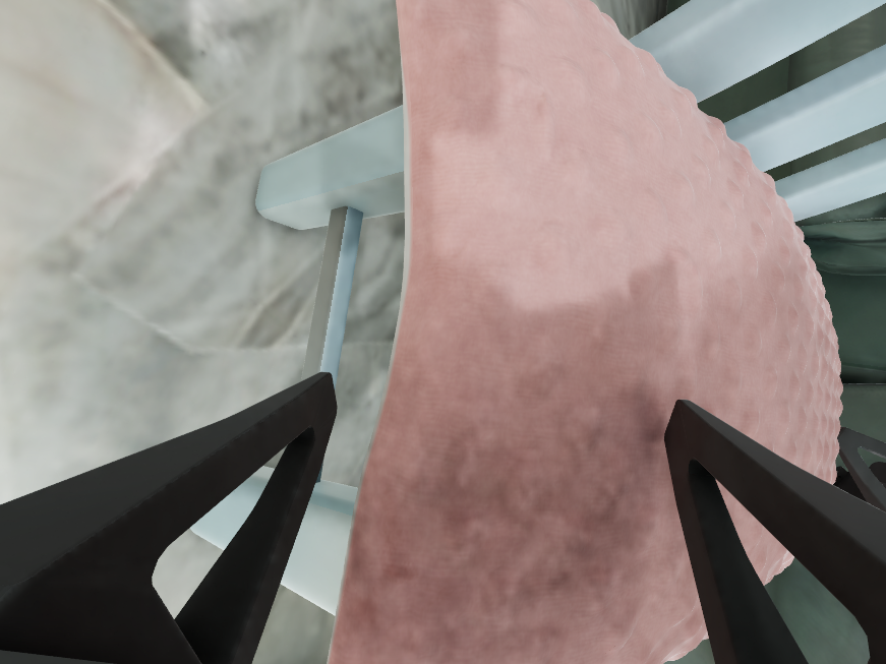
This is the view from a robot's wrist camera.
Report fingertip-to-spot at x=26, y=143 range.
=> 0.383 m
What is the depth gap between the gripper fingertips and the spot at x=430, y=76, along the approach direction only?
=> 0.040 m
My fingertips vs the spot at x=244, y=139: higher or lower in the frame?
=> lower
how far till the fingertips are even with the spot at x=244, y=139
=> 0.316 m
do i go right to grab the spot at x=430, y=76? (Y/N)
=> N
